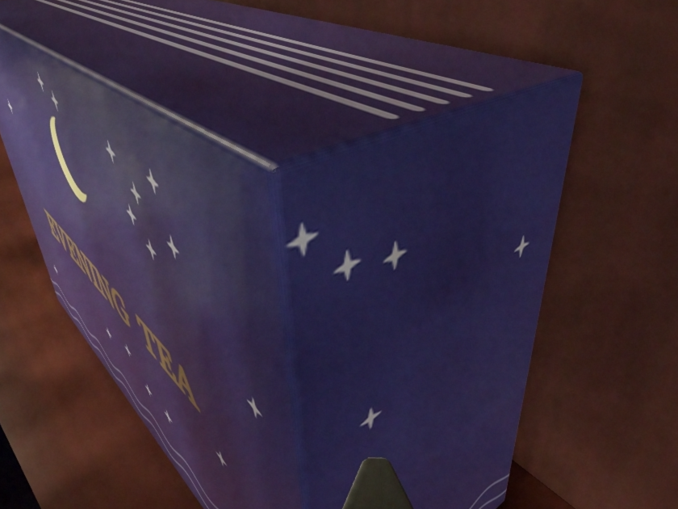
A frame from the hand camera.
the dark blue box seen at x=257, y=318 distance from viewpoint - 0.156 meters.
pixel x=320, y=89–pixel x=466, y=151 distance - 0.049 meters.
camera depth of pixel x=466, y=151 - 0.162 meters.
